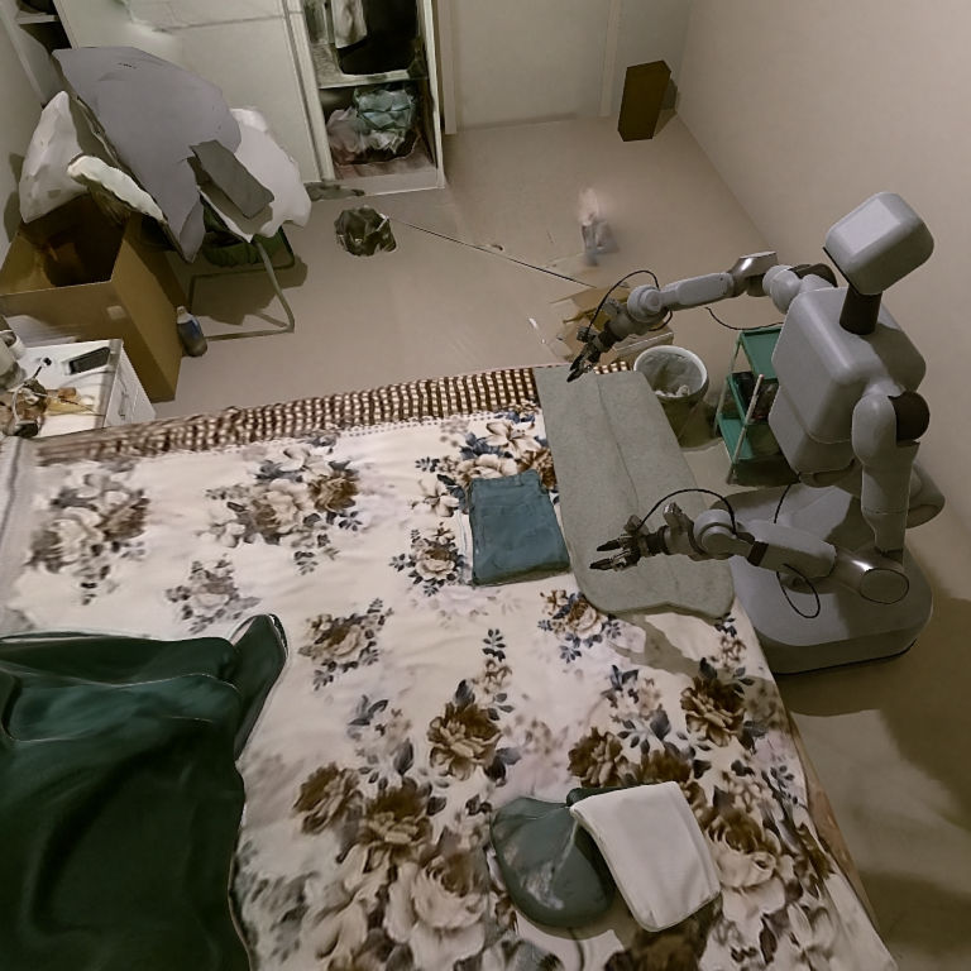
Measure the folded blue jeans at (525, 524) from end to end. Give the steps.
Physical size ≈ 23.3 cm
Edge pixels: (471, 533), (557, 519)
Size in pixels = √((557 - 471)² + (533 - 519)²) = 87 px
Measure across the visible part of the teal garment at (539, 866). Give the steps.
Physical size ≈ 18.6 cm
Edge pixels: (505, 884), (590, 842)
Size in pixels = √((590 - 505)² + (884 - 842)²) = 95 px
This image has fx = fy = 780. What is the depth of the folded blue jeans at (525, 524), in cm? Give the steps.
Depth = focal length · physical size / size in pixels = 780 · 23.3 / 87 = 208.9 cm
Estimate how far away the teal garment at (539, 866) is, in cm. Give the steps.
Depth = focal length · physical size / size in pixels = 780 · 18.6 / 95 = 152.7 cm
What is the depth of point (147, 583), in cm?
209.5
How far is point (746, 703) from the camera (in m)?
1.84
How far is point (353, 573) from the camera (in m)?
2.08
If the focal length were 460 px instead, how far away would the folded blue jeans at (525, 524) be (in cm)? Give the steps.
Depth = focal length · physical size / size in pixels = 460 · 23.3 / 87 = 123.2 cm
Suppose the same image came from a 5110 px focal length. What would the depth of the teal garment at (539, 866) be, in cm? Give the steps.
Depth = focal length · physical size / size in pixels = 5110 · 18.6 / 95 = 1000.5 cm
